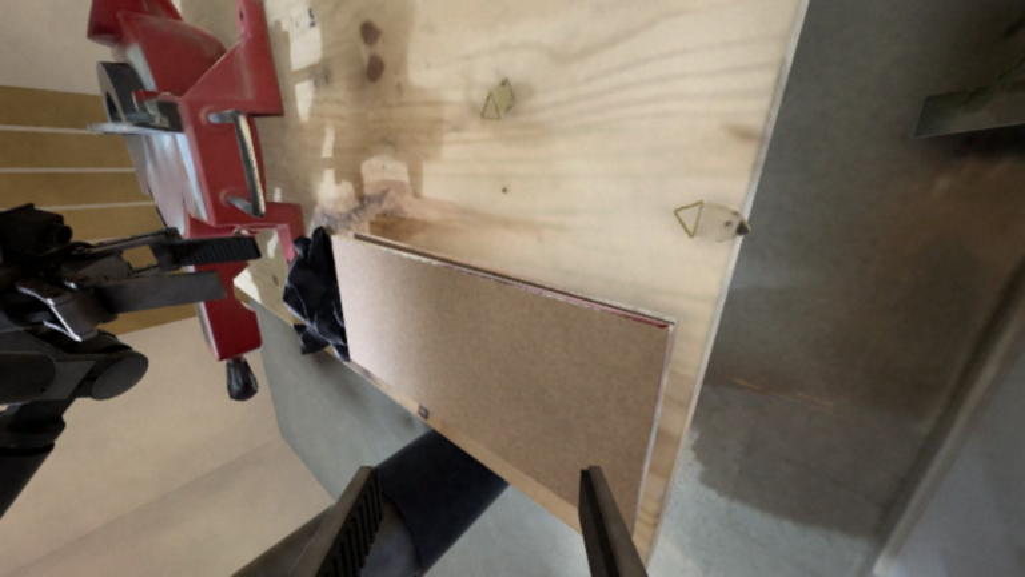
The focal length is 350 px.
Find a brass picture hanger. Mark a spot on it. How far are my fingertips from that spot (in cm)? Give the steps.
Where the fingertips would meet: pixel (483, 468), depth ~ 14.0 cm
Brass picture hanger: pixel (505, 102), depth ~ 20.9 cm
Ahead = object depth - fingertip depth = 20.9 - 14.0 = 6.9 cm
Right of the fingertips ~ 0.7 cm
Down from the fingertips ~ -18.2 cm
Distance = sqrt(ahead**2 + right**2 + down**2) = sqrt(6.9**2 + 0.7**2 + (-18.2)**2) = 19.5 cm
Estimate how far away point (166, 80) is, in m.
0.376
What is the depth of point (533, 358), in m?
0.201
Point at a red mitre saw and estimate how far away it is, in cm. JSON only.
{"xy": [164, 103], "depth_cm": 32.8}
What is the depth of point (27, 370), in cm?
39.1
